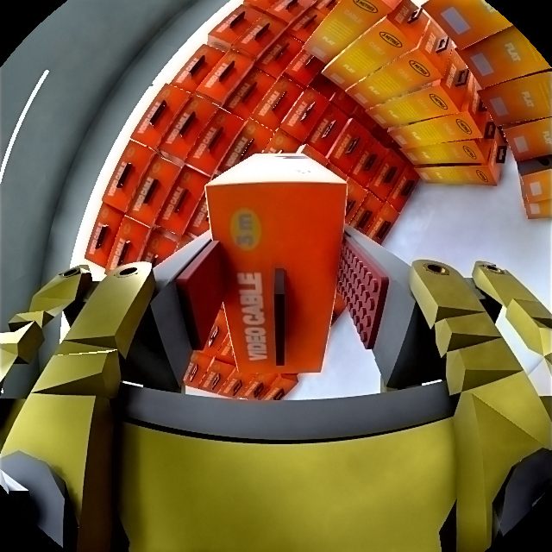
Determine whether the orange box at (273, 208) is wider than 78 millimetres. Answer yes or no.
=> No.
the video cable box at (433, 126) vs the orange box at (273, 208), which is further away
=> The video cable box.
